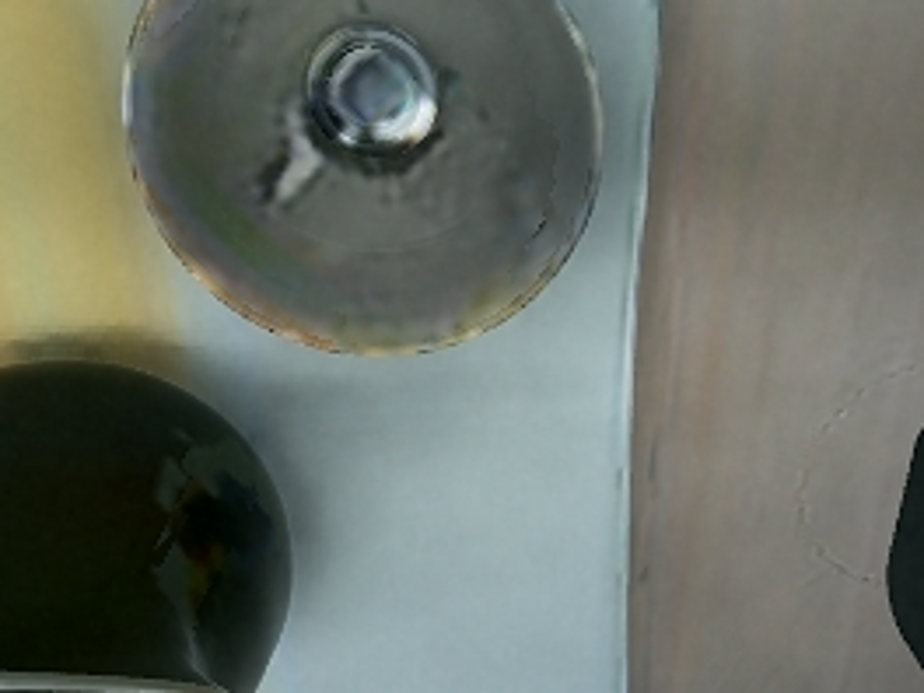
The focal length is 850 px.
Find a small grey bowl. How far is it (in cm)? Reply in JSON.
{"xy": [306, 127], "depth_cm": 15.3}
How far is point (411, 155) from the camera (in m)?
0.155
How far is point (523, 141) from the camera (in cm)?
14.8
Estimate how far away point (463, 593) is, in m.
0.201
